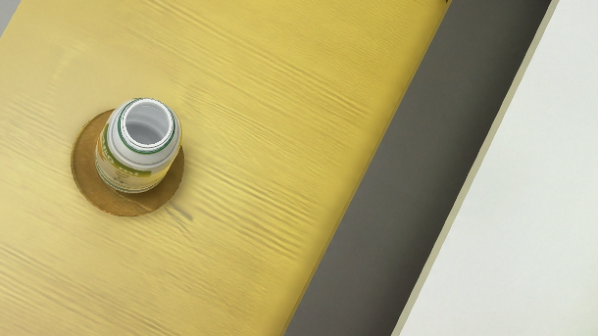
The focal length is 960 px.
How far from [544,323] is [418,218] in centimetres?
21.1

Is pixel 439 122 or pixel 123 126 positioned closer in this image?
pixel 123 126

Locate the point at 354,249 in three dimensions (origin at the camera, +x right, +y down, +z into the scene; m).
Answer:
(0.044, 0.064, 0.760)

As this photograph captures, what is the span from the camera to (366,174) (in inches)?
30.29

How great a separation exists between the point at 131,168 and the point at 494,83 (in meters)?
0.310

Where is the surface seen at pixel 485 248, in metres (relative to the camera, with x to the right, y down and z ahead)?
(0.111, 0.048, 0.574)

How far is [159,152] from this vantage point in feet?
2.256

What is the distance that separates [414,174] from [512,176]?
0.652 ft

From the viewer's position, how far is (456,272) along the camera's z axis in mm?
568

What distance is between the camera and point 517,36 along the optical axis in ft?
2.667

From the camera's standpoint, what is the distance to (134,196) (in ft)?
2.787

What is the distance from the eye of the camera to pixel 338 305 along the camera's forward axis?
75.2 centimetres

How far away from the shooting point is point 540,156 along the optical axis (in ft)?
1.930

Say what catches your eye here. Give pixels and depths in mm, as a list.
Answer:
- white plastic bottle [147, 134]: 854 mm

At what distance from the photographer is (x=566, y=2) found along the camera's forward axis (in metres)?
0.604

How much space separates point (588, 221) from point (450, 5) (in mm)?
276

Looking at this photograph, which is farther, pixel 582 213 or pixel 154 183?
pixel 154 183

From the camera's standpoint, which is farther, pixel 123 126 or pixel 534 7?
pixel 534 7
